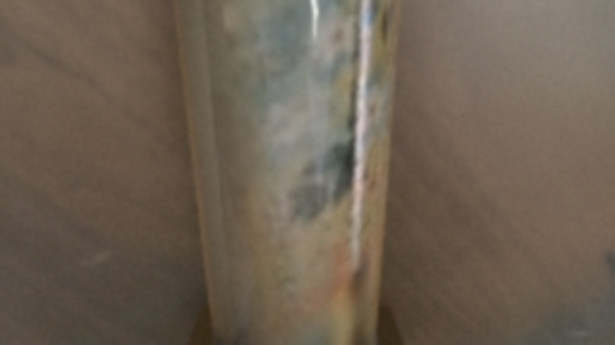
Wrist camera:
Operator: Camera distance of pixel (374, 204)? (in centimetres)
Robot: 10.1
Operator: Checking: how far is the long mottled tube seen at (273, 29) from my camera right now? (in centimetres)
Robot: 8.0
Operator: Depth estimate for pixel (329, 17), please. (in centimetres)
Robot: 8.0
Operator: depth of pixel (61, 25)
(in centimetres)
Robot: 11.6
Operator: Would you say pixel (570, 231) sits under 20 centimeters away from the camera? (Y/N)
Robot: Y
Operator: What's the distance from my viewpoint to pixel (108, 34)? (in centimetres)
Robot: 11.7
